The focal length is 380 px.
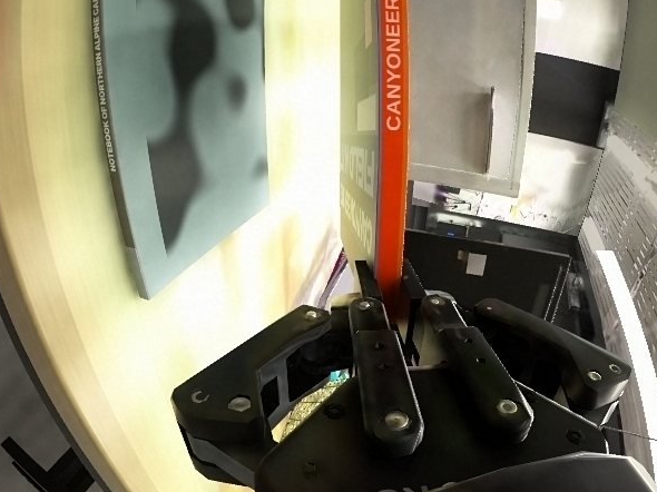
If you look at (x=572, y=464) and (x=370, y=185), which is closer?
(x=572, y=464)

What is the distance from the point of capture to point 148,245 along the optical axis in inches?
7.54

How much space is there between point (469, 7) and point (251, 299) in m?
1.321

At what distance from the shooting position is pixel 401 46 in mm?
123

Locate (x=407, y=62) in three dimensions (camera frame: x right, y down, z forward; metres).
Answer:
(0.028, -0.067, 0.125)

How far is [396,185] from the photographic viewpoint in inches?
5.47

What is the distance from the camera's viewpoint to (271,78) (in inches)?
11.73

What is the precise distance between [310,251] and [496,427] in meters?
0.401

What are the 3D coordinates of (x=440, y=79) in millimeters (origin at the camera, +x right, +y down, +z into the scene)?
(389, -593, 1220)

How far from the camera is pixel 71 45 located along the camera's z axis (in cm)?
12.5

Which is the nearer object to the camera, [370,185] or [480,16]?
[370,185]

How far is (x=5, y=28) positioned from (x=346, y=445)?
18.1 cm

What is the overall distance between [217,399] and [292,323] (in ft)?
0.124

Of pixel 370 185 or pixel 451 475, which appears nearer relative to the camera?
pixel 451 475

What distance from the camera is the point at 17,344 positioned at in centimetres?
20.5

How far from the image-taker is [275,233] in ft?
1.193

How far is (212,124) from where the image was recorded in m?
0.226
